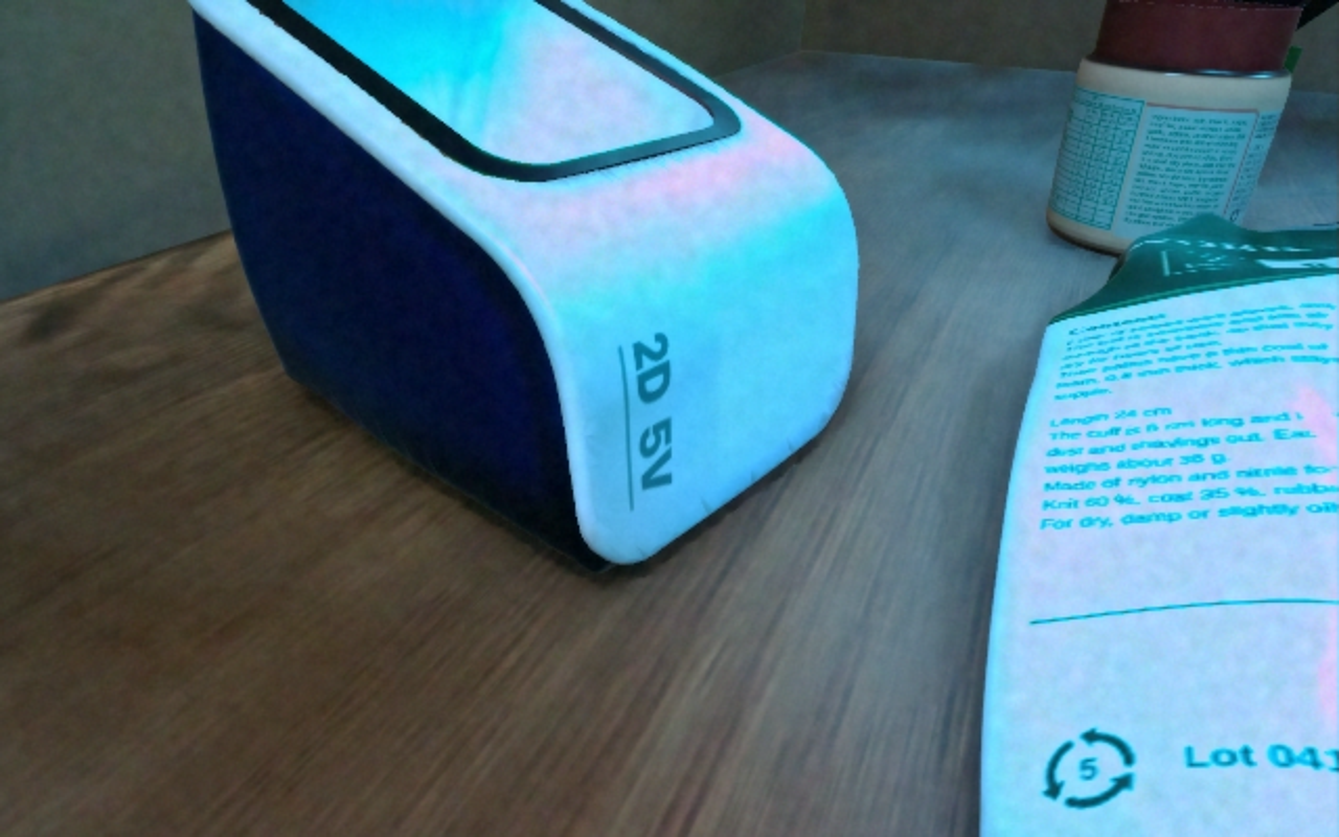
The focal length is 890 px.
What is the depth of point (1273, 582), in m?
0.113
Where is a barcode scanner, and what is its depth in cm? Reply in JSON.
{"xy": [574, 317], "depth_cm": 12.8}
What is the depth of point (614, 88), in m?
0.194
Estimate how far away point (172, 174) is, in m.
0.300
